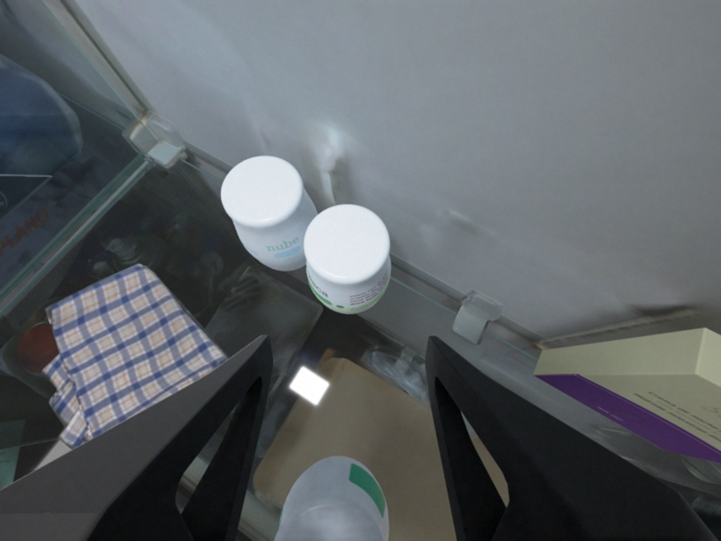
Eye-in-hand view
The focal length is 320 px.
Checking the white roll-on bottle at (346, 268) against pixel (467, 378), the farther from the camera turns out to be the white roll-on bottle at (346, 268).
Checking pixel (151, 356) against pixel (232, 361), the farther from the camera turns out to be pixel (151, 356).
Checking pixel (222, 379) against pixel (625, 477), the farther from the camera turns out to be pixel (222, 379).
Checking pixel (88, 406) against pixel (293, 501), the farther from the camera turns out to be pixel (88, 406).
